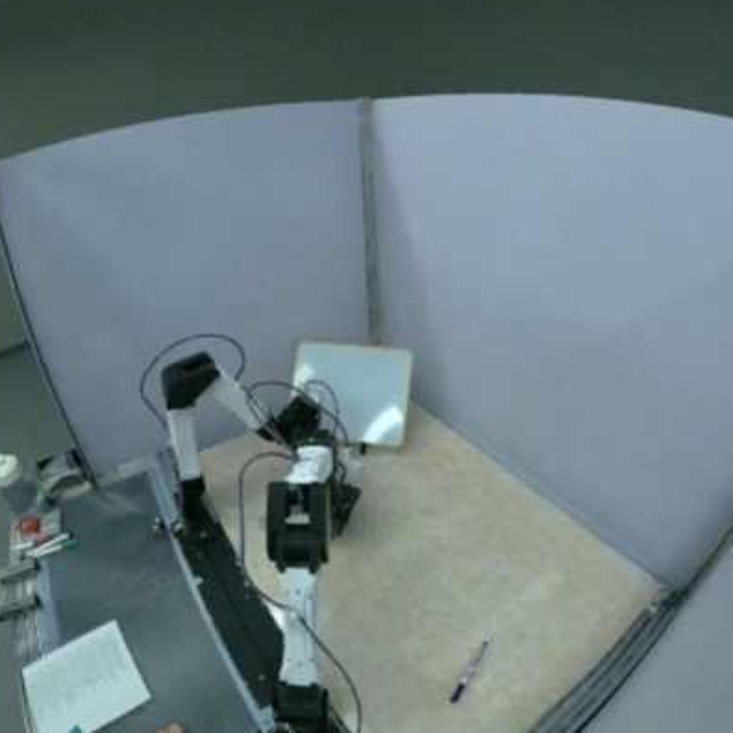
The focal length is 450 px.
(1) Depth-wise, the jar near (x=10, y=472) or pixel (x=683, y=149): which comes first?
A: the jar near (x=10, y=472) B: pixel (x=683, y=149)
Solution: B
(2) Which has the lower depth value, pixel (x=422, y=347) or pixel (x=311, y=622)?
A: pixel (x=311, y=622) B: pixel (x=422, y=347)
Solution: A
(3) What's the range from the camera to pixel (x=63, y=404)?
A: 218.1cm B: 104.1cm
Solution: B
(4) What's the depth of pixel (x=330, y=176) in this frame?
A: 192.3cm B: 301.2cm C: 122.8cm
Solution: C
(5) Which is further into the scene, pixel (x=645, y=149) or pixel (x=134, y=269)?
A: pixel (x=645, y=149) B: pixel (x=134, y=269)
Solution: B
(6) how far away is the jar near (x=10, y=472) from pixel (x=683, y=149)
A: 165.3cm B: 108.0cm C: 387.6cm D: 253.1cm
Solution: A
